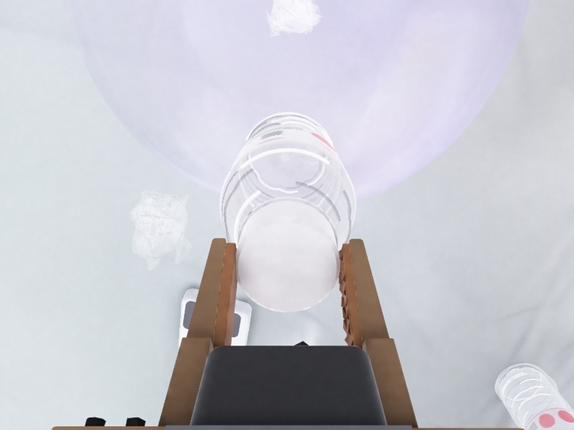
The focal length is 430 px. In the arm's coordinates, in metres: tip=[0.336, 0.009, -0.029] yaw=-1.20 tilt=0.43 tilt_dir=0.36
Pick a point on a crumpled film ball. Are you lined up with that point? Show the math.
Crumpled film ball: at (280, 19)
Spot straight below the gripper: (287, 243)
Error right in the picture: about -0.005 m
Error up in the picture: about 0.087 m
Picture right, in the arm's axes = (cos(yaw), sin(yaw)) = (cos(-1.20), sin(-1.20)) = (0.362, -0.932)
Picture up, in the arm's axes = (-sin(yaw), cos(yaw)) = (0.932, 0.362)
Move = error right * picture right + error up * picture up = -0.005 * (0.362, -0.932) + 0.087 * (0.932, 0.362) = (0.079, 0.036) m
Target = tip + move = (0.336, 0.009) + (0.079, 0.036) = (0.415, 0.045) m
Length of the move = sqrt(0.079^2 + 0.036^2) = 0.087 m
Lined up (within 0.02 m)? 0.087 >= 0.02, so no
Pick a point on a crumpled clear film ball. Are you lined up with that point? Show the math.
Crumpled clear film ball: at (158, 213)
Spot straight below the gripper: (287, 243)
Error right in the picture: about -0.122 m
Error up in the picture: about -0.082 m, after correcting for the viewing angle (in raw pixels, the point is above the landing spot)
Picture right, in the arm's axes = (cos(yaw), sin(yaw)) = (cos(-1.20), sin(-1.20)) = (0.362, -0.932)
Picture up, in the arm's axes = (-sin(yaw), cos(yaw)) = (0.932, 0.362)
Move = error right * picture right + error up * picture up = -0.122 * (0.362, -0.932) + (-0.082) * (0.932, 0.362) = (-0.121, 0.084) m
Target = tip + move = (0.336, 0.009) + (-0.121, 0.084) = (0.215, 0.093) m
Length of the move = sqrt((-0.121)^2 + 0.084^2) = 0.147 m
Lined up (within 0.02 m)? 0.147 >= 0.02, so no
